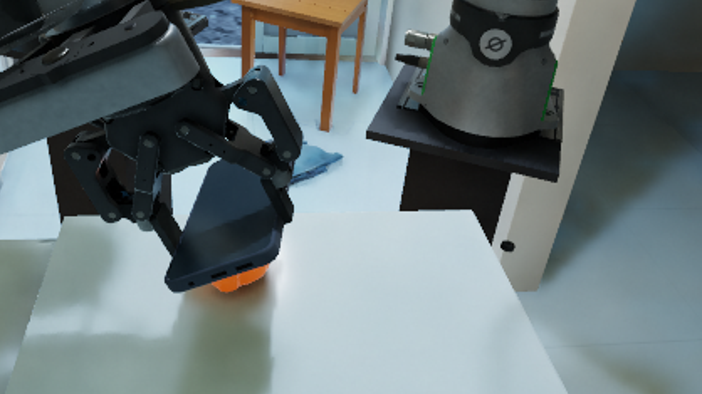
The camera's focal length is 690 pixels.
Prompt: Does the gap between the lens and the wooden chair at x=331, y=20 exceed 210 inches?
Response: No.

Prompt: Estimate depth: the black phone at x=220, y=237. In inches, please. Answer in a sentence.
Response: The black phone at x=220, y=237 has a depth from the camera of 18.4 inches.

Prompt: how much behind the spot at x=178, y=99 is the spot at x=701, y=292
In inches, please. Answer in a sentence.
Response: Compared with the spot at x=178, y=99, the spot at x=701, y=292 is farther from the lens by 62.9 inches.

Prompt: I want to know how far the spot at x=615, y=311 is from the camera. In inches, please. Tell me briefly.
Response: The spot at x=615, y=311 sits 75.3 inches from the camera.

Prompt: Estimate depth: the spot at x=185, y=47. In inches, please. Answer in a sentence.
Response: From the lens, the spot at x=185, y=47 is about 13.2 inches away.

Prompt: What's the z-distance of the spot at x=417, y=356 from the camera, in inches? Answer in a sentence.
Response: Measured from the camera, the spot at x=417, y=356 is 21.1 inches away.

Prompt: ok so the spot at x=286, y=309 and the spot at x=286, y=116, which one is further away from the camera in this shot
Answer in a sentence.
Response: Between the spot at x=286, y=309 and the spot at x=286, y=116, the one lying at greater depth is the spot at x=286, y=309.

